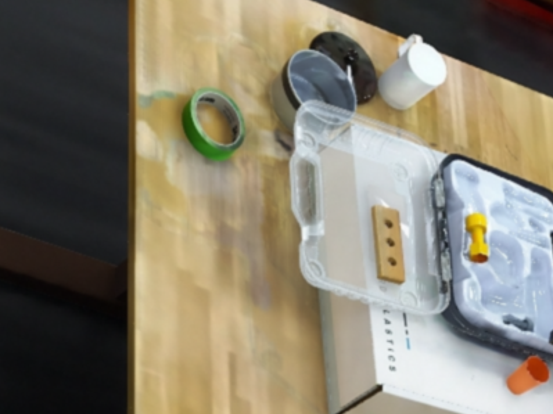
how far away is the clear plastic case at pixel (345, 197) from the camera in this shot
3.68 meters.
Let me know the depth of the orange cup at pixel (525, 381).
3.66 meters.
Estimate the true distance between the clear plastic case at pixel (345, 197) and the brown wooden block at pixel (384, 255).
0.10 meters.
